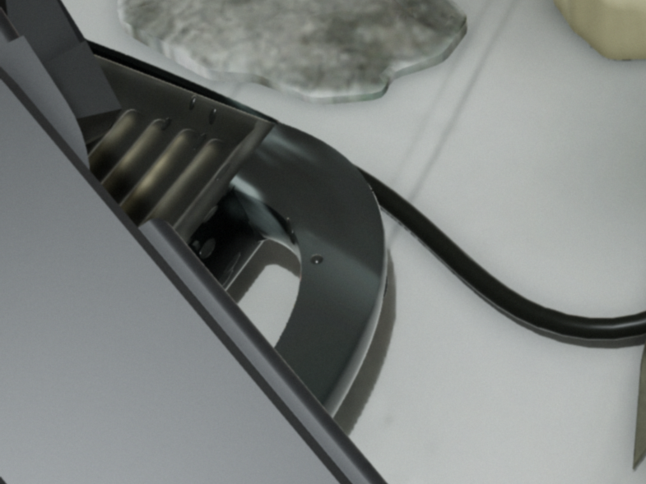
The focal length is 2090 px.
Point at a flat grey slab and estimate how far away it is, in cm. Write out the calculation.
Pixel: (304, 2)
Opposite edges: (121, 28), (460, 8)
Span in the image = sqrt((460 - 121)^2 + (28 - 8)^2) = 340 px
Physical span ≈ 12.1 cm
Depth = focal length * physical span / span in the image = 2090 * 12.1 / 340 = 74.4 cm
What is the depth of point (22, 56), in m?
0.346
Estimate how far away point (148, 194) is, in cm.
64.9
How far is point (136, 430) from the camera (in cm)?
31.8
